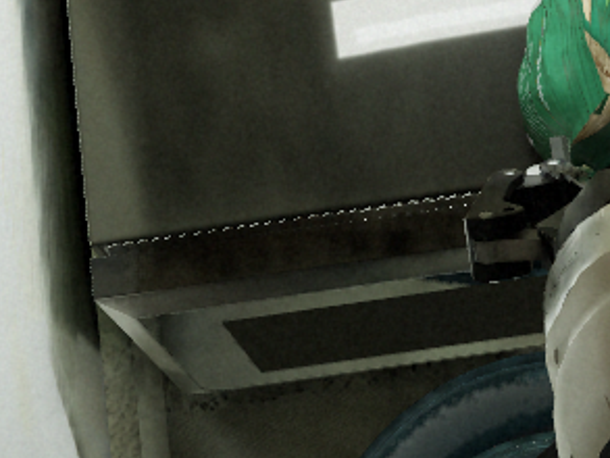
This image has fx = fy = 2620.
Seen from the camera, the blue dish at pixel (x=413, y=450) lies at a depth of 1.49 m.
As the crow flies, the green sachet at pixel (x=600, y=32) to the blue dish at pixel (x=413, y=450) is 0.35 m.
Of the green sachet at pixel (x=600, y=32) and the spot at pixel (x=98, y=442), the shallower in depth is the green sachet at pixel (x=600, y=32).
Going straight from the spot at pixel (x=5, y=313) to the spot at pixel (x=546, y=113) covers 0.28 m.
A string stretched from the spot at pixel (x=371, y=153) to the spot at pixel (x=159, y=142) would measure 0.11 m.
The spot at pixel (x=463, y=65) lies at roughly 1.35 m from the camera.
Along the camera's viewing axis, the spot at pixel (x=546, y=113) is 1.23 m out.
